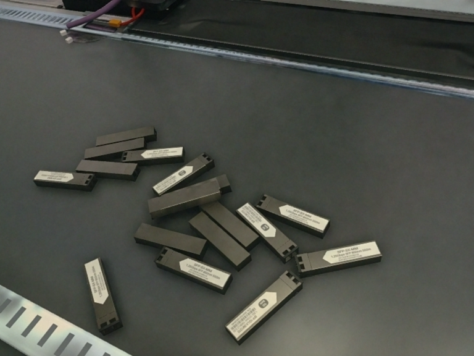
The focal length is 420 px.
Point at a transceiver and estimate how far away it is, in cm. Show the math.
Location: (100, 294)
Endpoints: (91, 299), (112, 293)
Apparent size = √((112 − 91)² + (299 − 293)²) = 22 px
Real size ≈ 1.5 cm
Distance = focal length × real size ÷ apparent size = 420 × 1.5 ÷ 22 = 28.6 cm
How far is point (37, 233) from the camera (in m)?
0.35
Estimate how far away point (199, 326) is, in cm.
27.5
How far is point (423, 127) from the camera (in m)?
0.37
